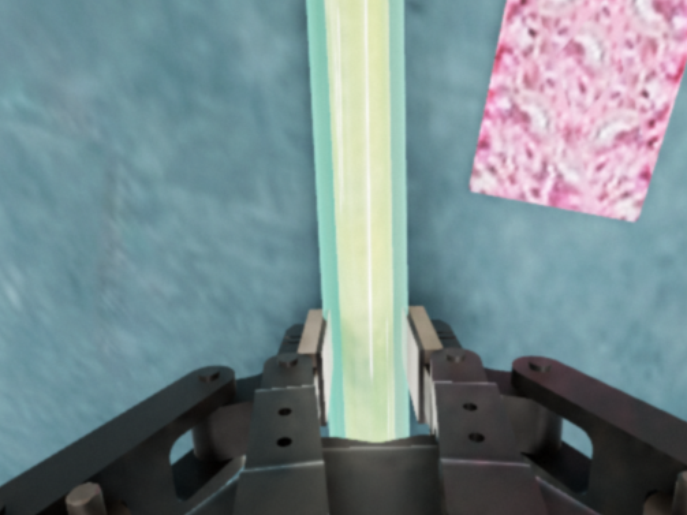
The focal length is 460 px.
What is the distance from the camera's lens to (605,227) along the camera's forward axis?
0.515ft

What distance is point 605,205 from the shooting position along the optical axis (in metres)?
0.154

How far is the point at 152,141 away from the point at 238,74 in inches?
1.40

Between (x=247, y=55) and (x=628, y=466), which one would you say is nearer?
(x=628, y=466)

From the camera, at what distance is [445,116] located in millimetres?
149

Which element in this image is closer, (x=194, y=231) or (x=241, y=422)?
(x=241, y=422)

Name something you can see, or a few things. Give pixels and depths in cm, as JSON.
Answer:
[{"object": "pink patterned card", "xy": [583, 7], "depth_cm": 14.1}]

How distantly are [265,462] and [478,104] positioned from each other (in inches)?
4.89

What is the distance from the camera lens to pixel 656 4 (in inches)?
5.52

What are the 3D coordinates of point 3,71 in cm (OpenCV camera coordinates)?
(-10.8, -5.9, 14.8)

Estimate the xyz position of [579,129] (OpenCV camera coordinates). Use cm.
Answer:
(7.4, -4.0, 14.8)

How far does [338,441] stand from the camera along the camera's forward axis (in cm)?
8.5

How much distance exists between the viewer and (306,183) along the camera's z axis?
0.155m

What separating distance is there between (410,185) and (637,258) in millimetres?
82

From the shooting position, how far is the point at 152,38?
145 mm

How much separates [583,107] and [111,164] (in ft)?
0.501

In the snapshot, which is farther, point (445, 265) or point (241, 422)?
point (445, 265)

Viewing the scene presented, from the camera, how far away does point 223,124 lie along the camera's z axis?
0.495 ft
